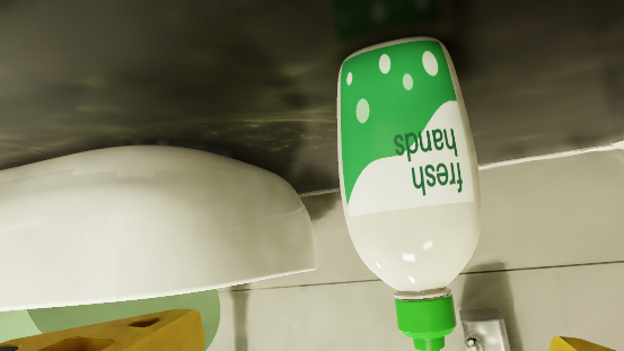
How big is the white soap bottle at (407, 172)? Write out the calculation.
Physical size ≈ 12.9 cm
Endpoints: (386, 42), (429, 300)
Apparent size = √((429 - 386)² + (300 - 42)²) = 262 px
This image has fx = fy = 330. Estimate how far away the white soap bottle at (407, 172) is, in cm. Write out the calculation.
Depth = focal length · physical size / apparent size = 330 · 12.9 / 262 = 16.2 cm
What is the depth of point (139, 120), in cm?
23.7
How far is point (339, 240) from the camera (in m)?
0.574
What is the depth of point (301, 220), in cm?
40.1
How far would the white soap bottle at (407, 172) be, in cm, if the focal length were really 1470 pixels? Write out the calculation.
Depth = focal length · physical size / apparent size = 1470 · 12.9 / 262 = 72.4 cm
